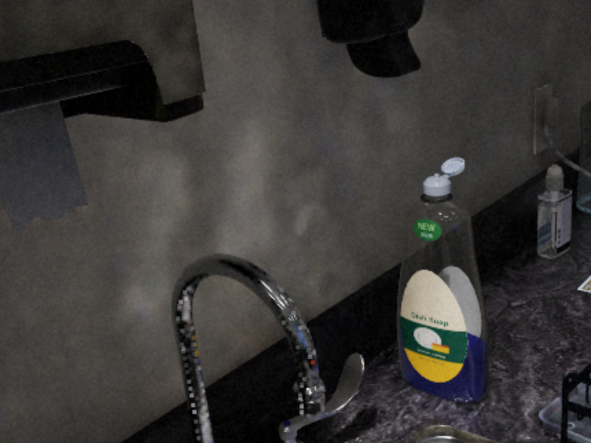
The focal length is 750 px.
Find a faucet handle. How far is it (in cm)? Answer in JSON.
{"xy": [355, 368], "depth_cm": 77.4}
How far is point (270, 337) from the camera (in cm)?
84.0
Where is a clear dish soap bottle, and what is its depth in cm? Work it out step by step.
Pixel: (452, 321)
Opposite edges: (397, 298), (483, 298)
Span in the image = 483 - 397 = 86 px
Real span ≈ 10.1 cm
Depth = focal length × real span / span in the image = 750 × 10.1 / 86 = 88.1 cm
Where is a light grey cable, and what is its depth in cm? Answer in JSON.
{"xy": [549, 117], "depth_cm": 131.7}
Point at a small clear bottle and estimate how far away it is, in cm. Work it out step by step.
Pixel: (547, 229)
Opposite edges: (554, 164), (554, 258)
Span in the image = 258 - 164 = 94 px
Real span ≈ 15.5 cm
Depth = focal length × real span / span in the image = 750 × 15.5 / 94 = 123.7 cm
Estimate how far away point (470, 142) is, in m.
1.142
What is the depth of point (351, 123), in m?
0.896
